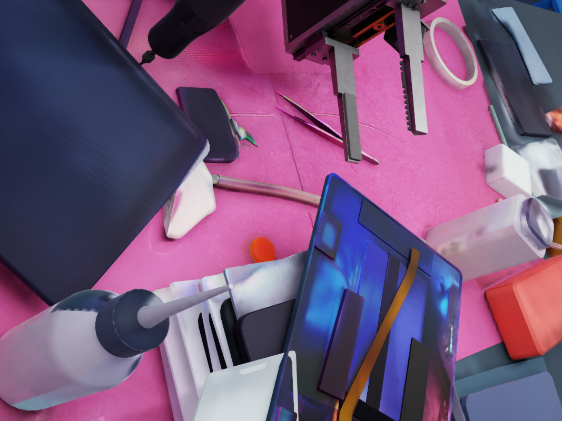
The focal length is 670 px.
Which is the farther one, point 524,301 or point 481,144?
point 481,144

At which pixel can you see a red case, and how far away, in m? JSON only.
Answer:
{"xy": [528, 328], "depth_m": 0.685}

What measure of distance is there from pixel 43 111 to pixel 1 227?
8.0 centimetres

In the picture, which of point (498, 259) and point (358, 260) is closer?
point (358, 260)

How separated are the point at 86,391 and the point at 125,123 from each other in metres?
0.187

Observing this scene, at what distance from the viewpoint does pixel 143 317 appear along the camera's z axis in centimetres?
28.9

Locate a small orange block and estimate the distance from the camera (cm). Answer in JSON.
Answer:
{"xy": [553, 118], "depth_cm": 97.5}

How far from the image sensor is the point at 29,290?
15.88 inches

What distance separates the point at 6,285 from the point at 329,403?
20.7 cm

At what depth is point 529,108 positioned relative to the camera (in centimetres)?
92.9

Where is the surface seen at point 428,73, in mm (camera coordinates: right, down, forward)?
(176, -163, 796)

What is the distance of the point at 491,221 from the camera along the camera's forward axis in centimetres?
61.4

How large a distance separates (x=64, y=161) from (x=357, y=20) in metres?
0.245

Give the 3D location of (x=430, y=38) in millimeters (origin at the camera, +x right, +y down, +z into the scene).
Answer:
(180, -207, 803)

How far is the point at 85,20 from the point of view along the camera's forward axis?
17.65 inches

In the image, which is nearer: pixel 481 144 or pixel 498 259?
pixel 498 259

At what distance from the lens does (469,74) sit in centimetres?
85.4

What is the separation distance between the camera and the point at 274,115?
595 millimetres

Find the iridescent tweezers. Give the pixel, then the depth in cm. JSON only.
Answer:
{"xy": [324, 128], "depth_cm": 62.8}

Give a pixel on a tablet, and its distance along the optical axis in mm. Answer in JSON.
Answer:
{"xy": [362, 275], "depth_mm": 475}

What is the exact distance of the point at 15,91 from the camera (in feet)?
1.307
